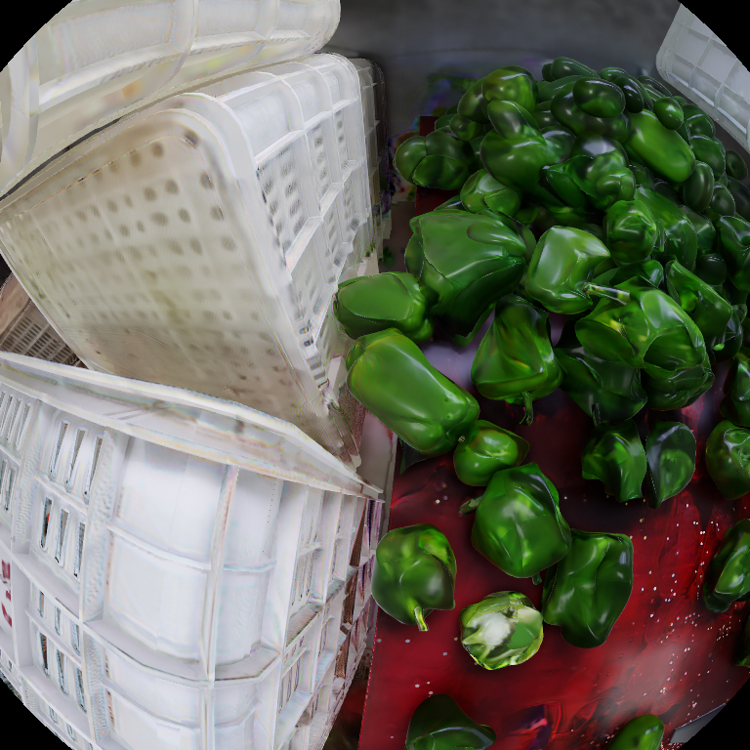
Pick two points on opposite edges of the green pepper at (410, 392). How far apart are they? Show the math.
Real size ≈ 12.3 cm
Endpoints: (373, 333), (447, 452)
Size in pixels = √((447 − 373)² + (452 − 333)²) = 140 px
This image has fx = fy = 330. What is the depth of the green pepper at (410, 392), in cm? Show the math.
Distance from the camera = focal length × real size ÷ size in pixels = 330 × 12.3 ÷ 140 = 29.0 cm
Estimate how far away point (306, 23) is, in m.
0.153
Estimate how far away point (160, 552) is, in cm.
8.1
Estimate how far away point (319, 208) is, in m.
0.247
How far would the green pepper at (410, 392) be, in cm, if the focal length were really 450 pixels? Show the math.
Distance from the camera = focal length × real size ÷ size in pixels = 450 × 12.3 ÷ 140 = 39.5 cm
